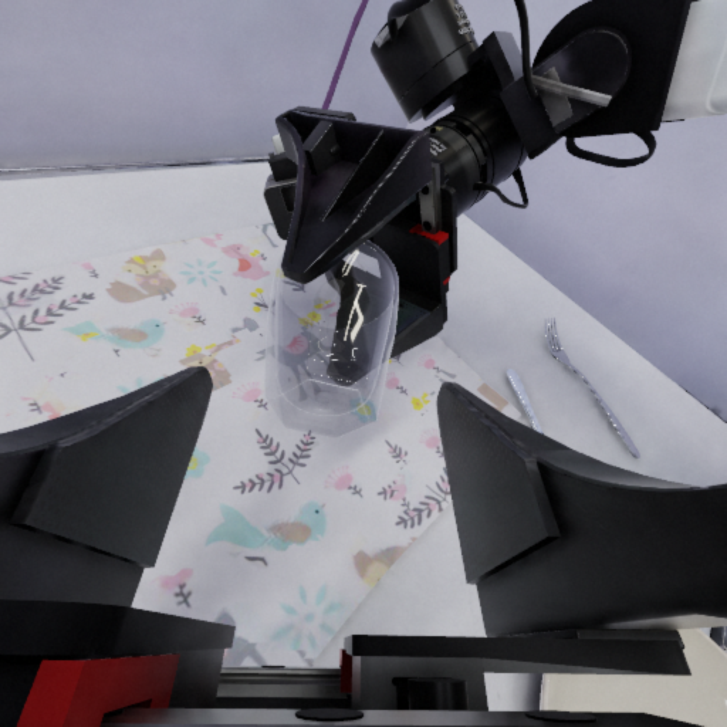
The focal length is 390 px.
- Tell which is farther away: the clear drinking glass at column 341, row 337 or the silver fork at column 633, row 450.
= silver fork
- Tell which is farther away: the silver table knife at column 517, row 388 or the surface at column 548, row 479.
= silver table knife at column 517, row 388
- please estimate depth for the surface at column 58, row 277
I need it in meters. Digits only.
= 0.319
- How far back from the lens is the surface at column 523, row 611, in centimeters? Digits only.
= 8.9
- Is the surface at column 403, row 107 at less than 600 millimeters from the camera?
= yes
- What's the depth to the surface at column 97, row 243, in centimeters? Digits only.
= 35.7
